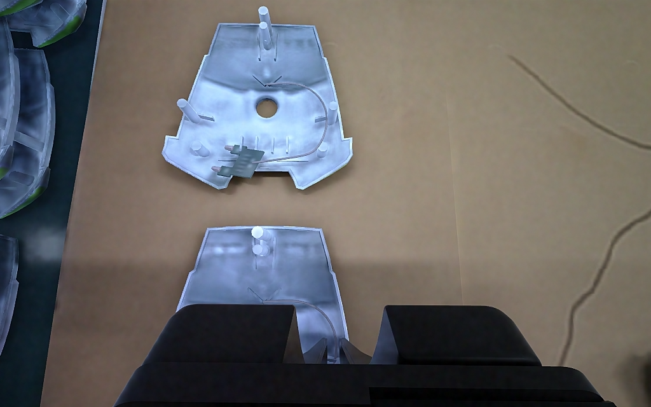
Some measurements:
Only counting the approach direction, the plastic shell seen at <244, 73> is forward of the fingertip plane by 0.110 m.
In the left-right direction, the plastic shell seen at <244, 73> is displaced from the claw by 0.058 m left.
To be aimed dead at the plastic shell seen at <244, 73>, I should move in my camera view up.
